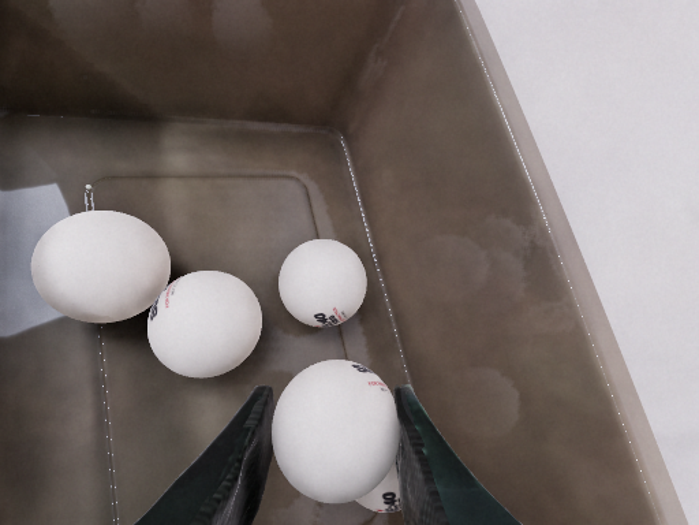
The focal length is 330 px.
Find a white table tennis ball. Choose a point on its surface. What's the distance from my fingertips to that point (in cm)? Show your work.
Where the fingertips would meet: pixel (337, 405), depth ≈ 11.6 cm
White table tennis ball: pixel (313, 435), depth ≈ 8.8 cm
Forward = object depth − fingertip depth = 8.8 − 11.6 = -2.8 cm
Right of the fingertips ≈ -0.5 cm
Down from the fingertips ≈ -0.5 cm
Distance = √(forward² + right² + down²) = √((-2.8)² + (-0.5)² + (-0.5)²) = 2.9 cm
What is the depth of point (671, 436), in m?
0.208
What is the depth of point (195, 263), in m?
0.152
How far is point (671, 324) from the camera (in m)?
0.203
